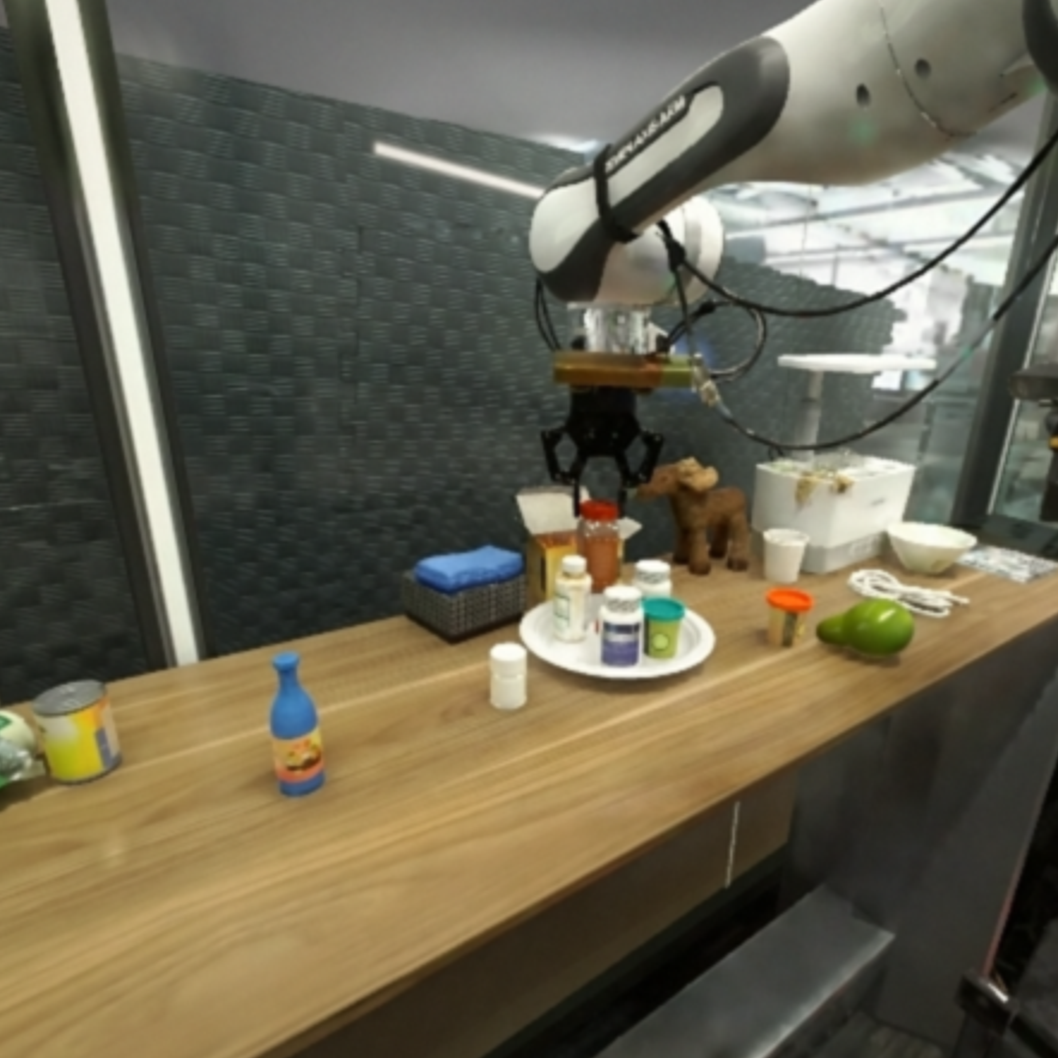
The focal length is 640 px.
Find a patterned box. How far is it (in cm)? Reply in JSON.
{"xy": [467, 616], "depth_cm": 72.0}
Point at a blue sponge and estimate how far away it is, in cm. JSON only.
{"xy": [491, 558], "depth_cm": 76.1}
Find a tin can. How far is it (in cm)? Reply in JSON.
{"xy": [68, 709], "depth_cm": 46.8}
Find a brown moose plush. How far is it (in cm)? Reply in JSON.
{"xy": [683, 494], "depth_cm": 91.6}
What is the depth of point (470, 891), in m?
0.404
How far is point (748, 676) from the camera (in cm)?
67.1
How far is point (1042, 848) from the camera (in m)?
1.891
